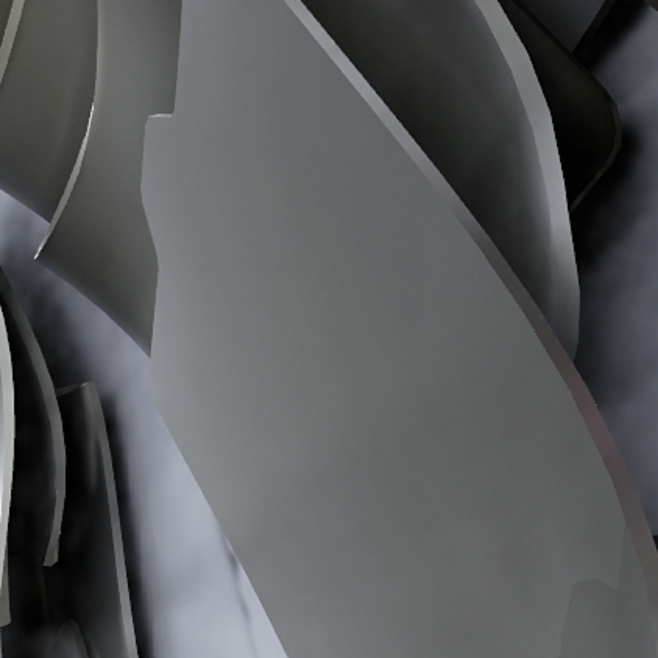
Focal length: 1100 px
the curved gray panel at pixel (509,498) separation from fingertips - 3.3 cm.
jaw tips to the point at (587,304) forward along the gripper's pointing direction - 5.2 cm.
fingertip distance (the point at (240,315)) - 8.3 cm.
